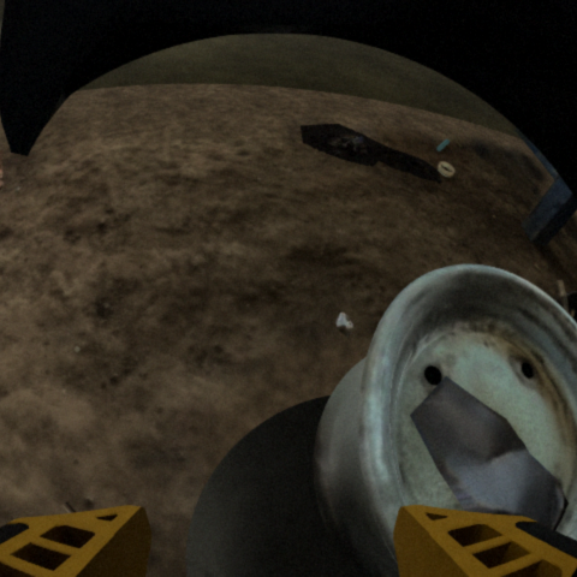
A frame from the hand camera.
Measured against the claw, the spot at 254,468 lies left.
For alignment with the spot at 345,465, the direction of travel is right.
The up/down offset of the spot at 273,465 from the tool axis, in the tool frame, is 0.060 meters down.
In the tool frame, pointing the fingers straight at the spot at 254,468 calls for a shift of 0.011 meters to the left and 0.060 meters down.
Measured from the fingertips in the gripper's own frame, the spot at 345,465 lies 0.037 meters to the right, 0.039 meters down and 0.076 meters forward.
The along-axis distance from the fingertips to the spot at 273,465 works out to 0.105 meters.
